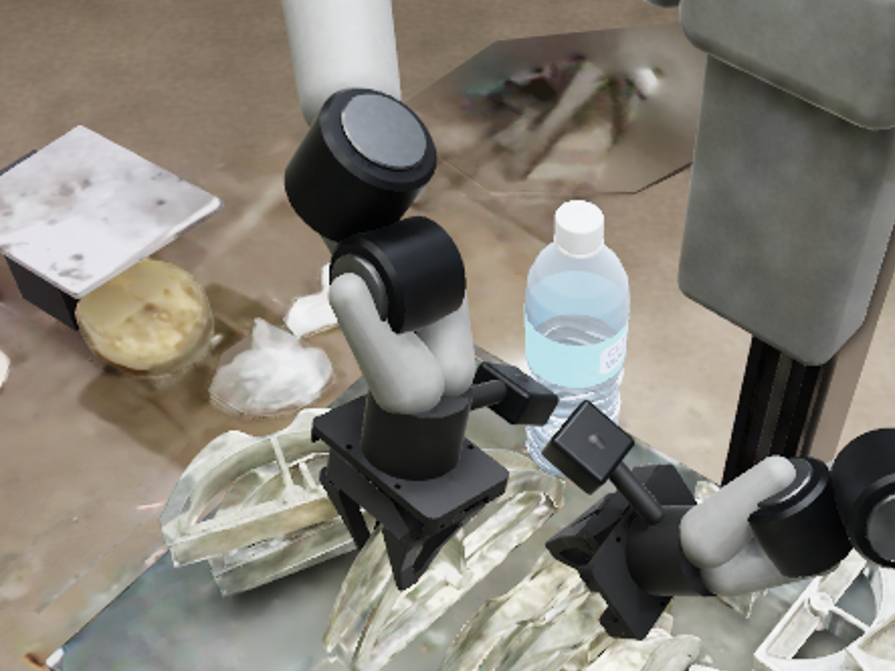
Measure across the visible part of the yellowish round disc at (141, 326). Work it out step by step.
True size ≈ 23.2 cm
Edge pixels: (96, 355), (203, 288)
Size in pixels = √((203 − 96)² + (355 − 288)²) = 126 px
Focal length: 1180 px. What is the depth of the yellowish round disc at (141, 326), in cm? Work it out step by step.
Distance = focal length × true size / size in pixels = 1180 × 23.2 / 126 = 217.3 cm
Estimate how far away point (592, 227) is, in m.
0.807
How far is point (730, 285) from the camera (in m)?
1.070
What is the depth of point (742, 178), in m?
0.982
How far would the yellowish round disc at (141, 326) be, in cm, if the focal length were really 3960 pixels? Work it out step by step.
Distance = focal length × true size / size in pixels = 3960 × 23.2 / 126 = 729.1 cm
